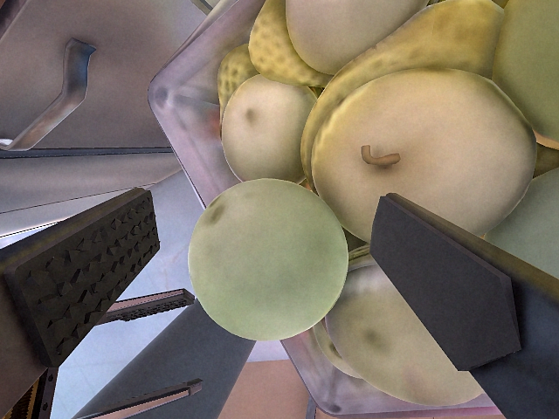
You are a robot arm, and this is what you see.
the cabinet door at (63,180) range from camera: 22.1 inches
distance between the pale green melon at (257,261) and the cabinet door at (63,180): 27.6 inches
direct distance the point at (242,305)–the point at (289,207): 2.0 inches
depth to the pale green melon at (257,261): 4.2 inches
sensor-to-point at (555,340) distance: 1.5 inches
farther from lens, the point at (113,417) or the point at (31,132): the point at (31,132)
